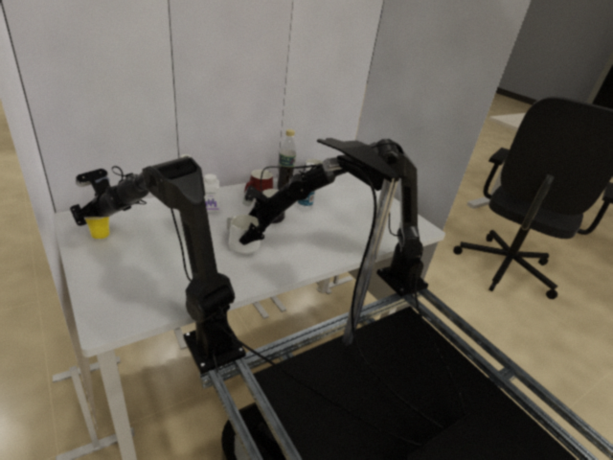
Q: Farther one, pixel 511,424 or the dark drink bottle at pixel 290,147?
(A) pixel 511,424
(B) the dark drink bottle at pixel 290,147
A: (B)
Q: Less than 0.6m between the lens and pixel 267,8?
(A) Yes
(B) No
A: (B)
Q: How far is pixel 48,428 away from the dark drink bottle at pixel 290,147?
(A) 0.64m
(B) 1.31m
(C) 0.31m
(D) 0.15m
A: (B)
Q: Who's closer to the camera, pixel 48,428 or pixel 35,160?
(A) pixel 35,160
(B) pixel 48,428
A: (A)
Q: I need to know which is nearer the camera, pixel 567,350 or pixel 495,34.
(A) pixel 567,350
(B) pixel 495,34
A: (B)
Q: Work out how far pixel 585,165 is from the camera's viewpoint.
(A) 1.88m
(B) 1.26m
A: (A)
